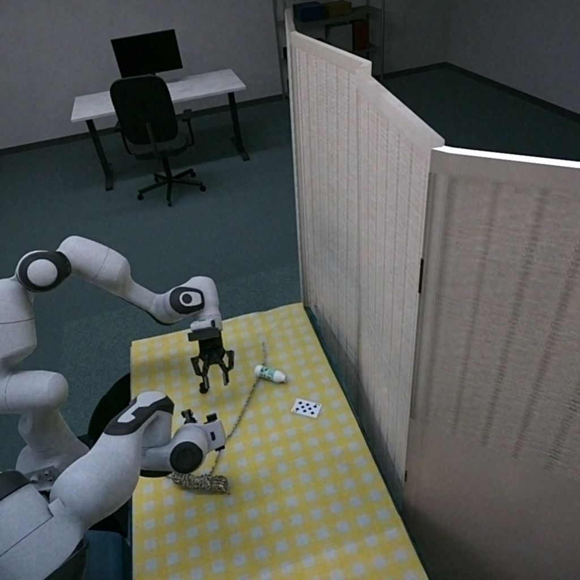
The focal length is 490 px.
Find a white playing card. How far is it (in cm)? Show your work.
Position in the image: (308, 411)
Edge pixels: (294, 404), (318, 411)
Size in the image = √((318 - 294)² + (411 - 404)²) = 25 px
Real size ≈ 8.5 cm
Distance = focal length · real size / size in the image = 490 · 8.5 / 25 = 166.6 cm
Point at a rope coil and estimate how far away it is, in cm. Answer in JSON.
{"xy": [221, 482], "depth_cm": 137.4}
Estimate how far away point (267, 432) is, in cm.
153.1
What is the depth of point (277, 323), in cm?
192.1
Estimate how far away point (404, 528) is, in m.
1.253
